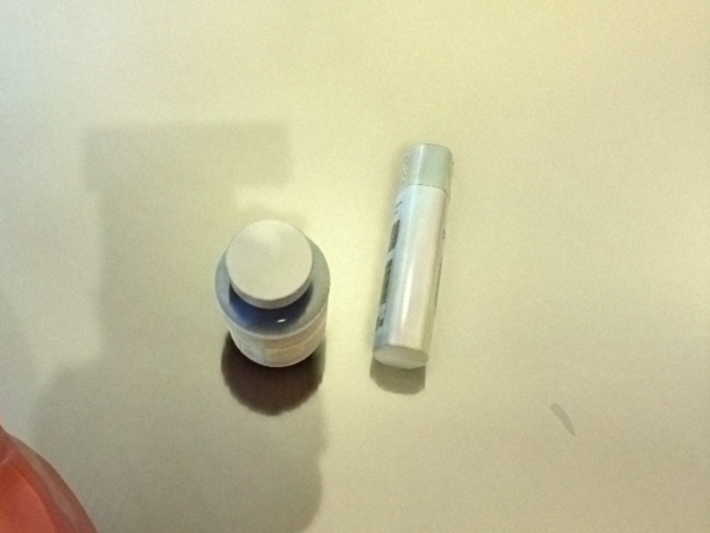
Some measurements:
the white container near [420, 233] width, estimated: 0.030m
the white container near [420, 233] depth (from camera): 0.377m
